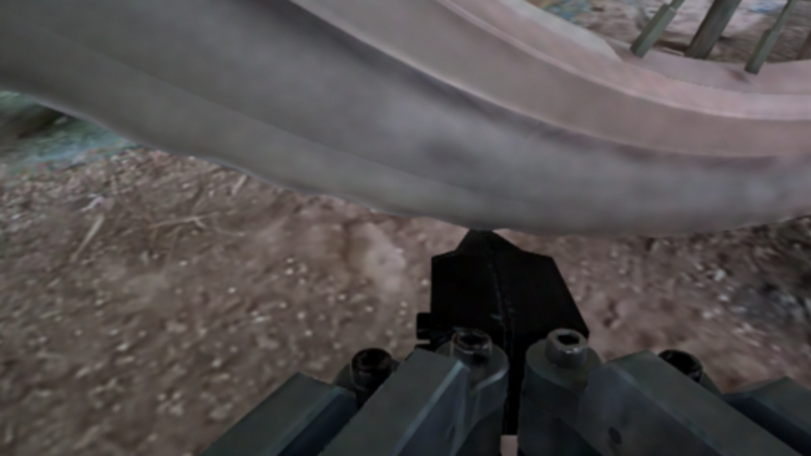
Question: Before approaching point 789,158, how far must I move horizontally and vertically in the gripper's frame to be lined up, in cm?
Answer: Go 8.5 cm to the right and 1.8 cm up.

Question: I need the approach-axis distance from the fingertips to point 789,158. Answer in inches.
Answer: 0.4 in ahead.

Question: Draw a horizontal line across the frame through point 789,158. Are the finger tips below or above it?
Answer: The finger tips appear below point 789,158 in the frame.

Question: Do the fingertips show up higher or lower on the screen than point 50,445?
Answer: The fingertips are higher in the picture.

